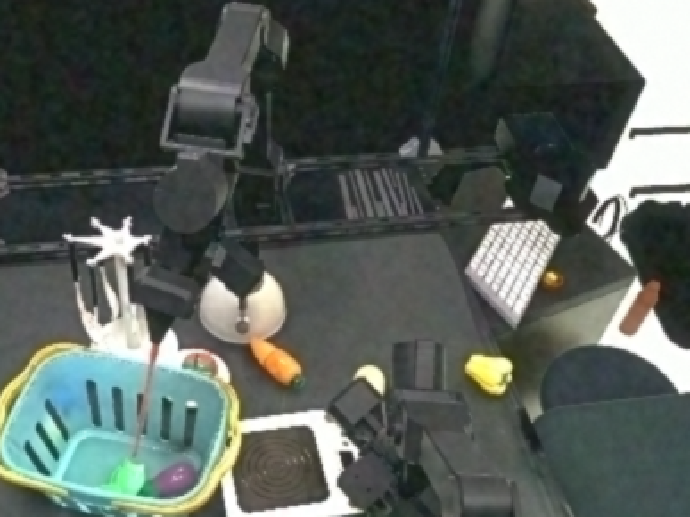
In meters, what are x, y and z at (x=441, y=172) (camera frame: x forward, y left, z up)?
(1.530, -0.177, 0.157)

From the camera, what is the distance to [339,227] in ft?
4.26

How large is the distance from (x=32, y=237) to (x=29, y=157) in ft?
0.50

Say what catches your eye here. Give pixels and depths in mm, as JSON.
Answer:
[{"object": "teal basket", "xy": [66, 387], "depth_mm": 936}]

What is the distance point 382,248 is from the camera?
4.269 ft

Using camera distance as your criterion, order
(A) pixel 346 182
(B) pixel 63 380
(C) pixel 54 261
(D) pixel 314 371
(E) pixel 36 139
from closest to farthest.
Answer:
(B) pixel 63 380
(D) pixel 314 371
(C) pixel 54 261
(E) pixel 36 139
(A) pixel 346 182

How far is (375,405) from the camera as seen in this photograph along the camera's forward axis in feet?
3.10

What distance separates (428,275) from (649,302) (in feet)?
3.75

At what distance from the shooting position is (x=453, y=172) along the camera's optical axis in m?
1.54

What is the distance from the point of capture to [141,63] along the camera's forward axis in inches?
49.16

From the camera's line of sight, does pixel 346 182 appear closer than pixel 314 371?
No

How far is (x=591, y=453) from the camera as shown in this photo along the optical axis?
1347mm

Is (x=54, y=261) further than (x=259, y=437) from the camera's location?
Yes

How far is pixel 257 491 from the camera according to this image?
0.92 m

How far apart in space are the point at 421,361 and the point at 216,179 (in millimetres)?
282

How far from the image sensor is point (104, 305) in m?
1.14

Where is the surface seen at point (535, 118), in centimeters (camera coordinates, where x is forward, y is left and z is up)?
(148.7, -33.6, 24.4)

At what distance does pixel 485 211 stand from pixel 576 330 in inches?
20.83
